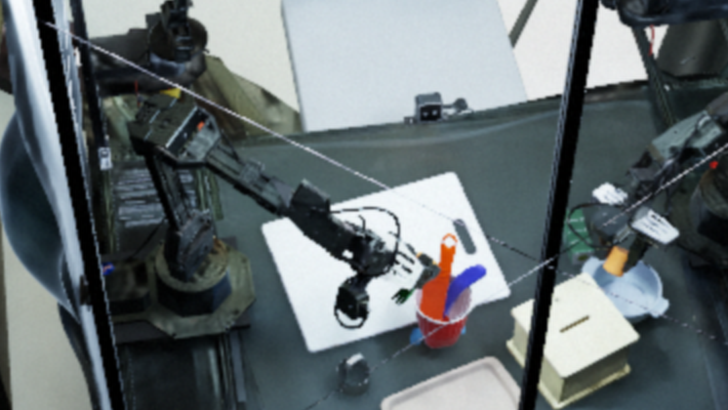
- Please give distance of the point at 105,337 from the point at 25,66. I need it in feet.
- about 1.7 feet
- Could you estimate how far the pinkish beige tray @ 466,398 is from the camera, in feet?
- about 9.6 feet
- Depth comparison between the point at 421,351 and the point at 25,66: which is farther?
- the point at 421,351
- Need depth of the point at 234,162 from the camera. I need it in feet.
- about 8.7 feet
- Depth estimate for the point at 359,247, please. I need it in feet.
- about 8.8 feet
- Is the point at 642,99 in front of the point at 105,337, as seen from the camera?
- no
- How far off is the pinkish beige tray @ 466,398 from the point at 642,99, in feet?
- about 2.4 feet
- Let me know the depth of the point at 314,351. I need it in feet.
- about 9.8 feet
